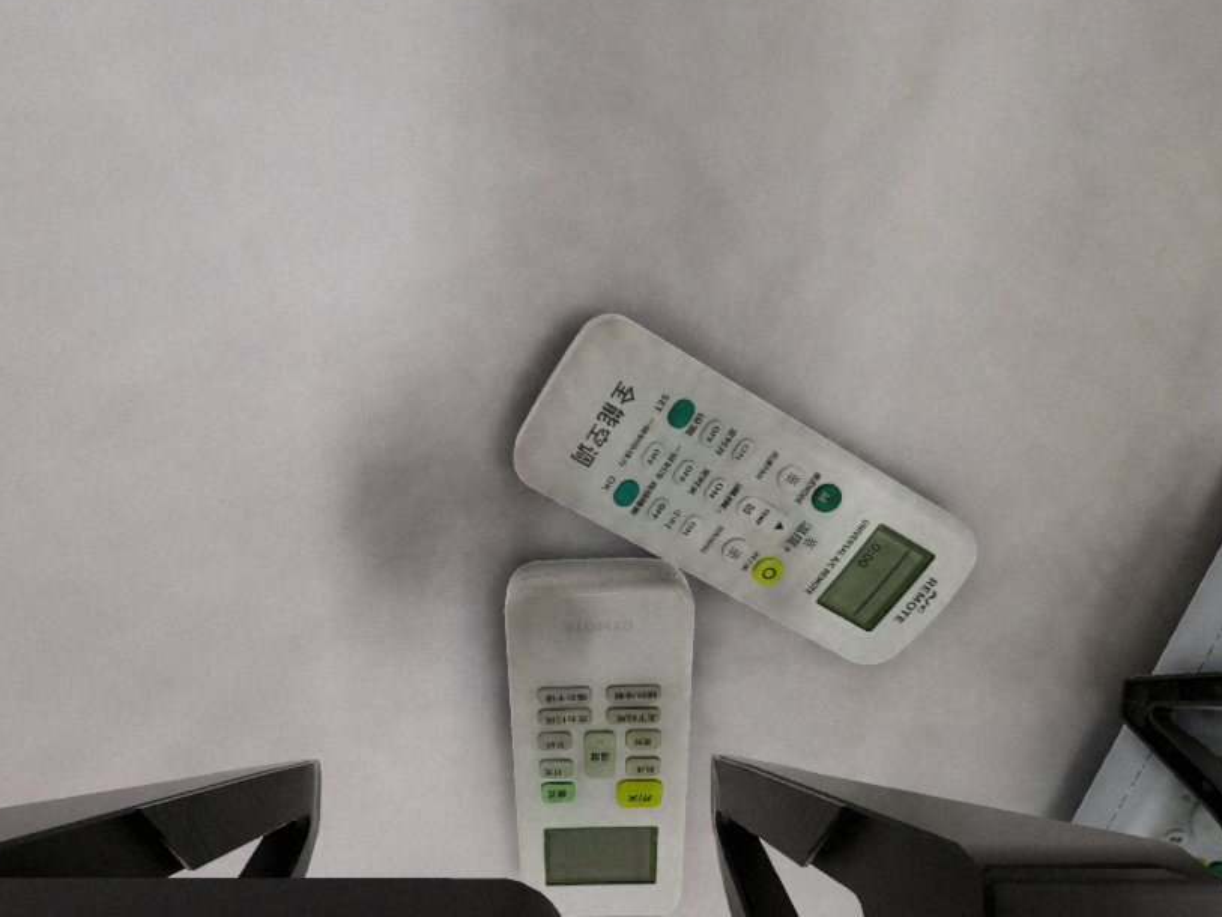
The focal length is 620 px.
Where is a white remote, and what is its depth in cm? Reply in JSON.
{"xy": [600, 647], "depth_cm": 17.8}
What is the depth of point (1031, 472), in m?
0.18
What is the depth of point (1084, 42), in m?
0.15
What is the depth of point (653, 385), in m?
0.15
